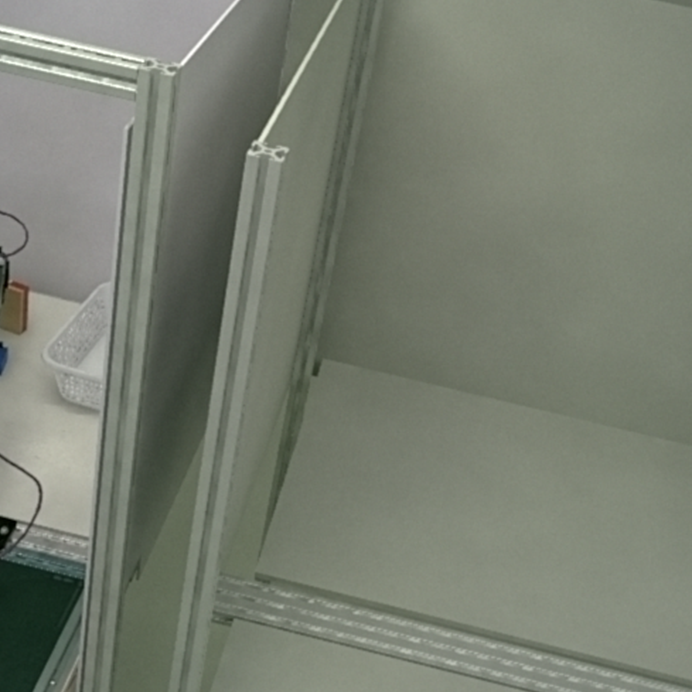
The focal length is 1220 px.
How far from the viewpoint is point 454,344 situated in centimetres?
268.9

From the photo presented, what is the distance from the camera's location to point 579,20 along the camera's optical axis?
2276 millimetres

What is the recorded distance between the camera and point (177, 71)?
1.354 meters

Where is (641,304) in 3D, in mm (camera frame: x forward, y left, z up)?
(2568, -618, 86)

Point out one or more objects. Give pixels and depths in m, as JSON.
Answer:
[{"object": "white plastic basket", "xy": [78, 375], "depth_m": 2.355}]

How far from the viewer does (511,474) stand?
250.2cm

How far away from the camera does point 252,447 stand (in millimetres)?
2209

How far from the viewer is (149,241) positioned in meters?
1.444

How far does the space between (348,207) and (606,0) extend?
0.663 m

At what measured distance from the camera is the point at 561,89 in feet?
7.715

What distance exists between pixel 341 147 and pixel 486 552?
0.837 meters

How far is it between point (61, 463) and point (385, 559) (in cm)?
62.8

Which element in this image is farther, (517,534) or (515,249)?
(515,249)

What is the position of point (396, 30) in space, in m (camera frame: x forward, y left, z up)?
(2.339, -0.098, 0.607)

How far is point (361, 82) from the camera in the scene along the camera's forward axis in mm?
2358

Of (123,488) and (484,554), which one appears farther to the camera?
(484,554)

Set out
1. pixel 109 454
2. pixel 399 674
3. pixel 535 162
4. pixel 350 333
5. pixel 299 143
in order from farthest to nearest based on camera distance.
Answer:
1. pixel 350 333
2. pixel 535 162
3. pixel 399 674
4. pixel 299 143
5. pixel 109 454

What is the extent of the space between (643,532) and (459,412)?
0.465 m
